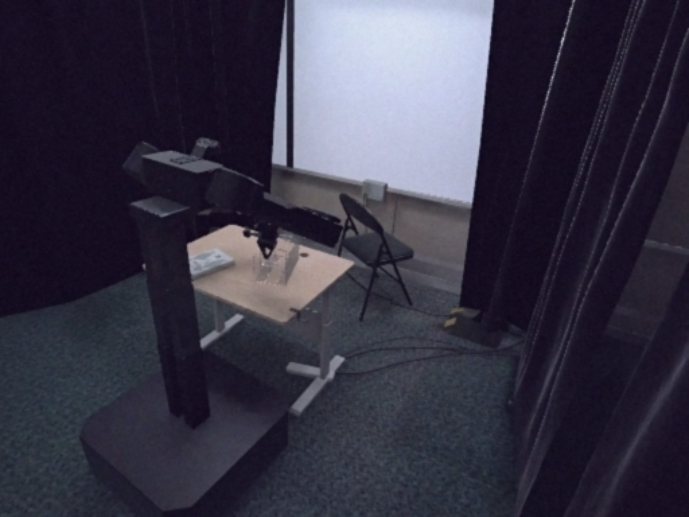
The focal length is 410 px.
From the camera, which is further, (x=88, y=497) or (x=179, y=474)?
(x=88, y=497)

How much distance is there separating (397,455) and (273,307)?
866 millimetres

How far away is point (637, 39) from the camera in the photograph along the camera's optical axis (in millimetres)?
1309

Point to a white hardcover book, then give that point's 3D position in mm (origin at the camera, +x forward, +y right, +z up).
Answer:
(207, 261), at (1875, -621, -15)

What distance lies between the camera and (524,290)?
99.31 inches

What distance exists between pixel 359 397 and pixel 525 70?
73.87 inches

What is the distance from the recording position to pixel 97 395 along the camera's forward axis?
6.608 feet

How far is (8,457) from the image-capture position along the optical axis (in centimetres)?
170.1

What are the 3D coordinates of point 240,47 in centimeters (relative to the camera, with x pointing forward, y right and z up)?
(282.0, -71.3, 144.0)

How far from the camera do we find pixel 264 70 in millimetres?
2736

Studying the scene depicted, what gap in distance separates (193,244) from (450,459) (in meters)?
1.593

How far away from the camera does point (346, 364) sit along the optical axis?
232.0 cm

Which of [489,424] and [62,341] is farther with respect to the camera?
[62,341]

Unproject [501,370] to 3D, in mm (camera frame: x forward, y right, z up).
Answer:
(2351, 894, -641)

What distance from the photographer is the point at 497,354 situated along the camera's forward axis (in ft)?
8.039

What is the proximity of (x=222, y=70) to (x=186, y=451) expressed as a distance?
2432 mm

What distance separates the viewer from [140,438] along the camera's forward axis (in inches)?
60.41

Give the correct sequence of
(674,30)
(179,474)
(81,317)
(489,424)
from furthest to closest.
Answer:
(81,317) > (489,424) > (179,474) > (674,30)
